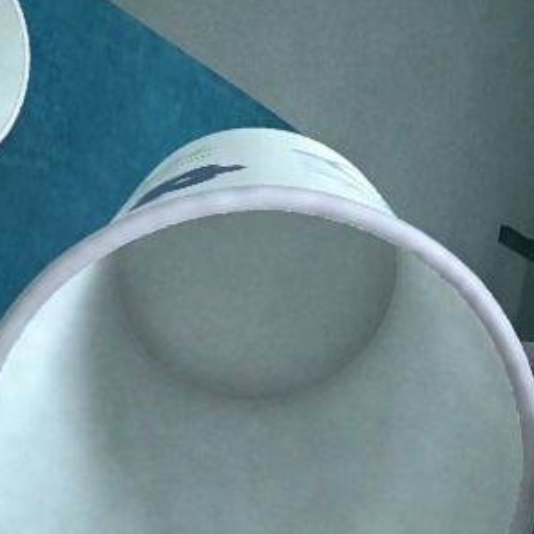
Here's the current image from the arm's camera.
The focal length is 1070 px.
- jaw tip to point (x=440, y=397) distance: 31 millimetres.
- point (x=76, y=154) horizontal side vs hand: Left.
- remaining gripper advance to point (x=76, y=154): 416 millimetres.
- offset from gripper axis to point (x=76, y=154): 102 millimetres to the left / 52 millimetres down.
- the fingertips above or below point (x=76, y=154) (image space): Below.
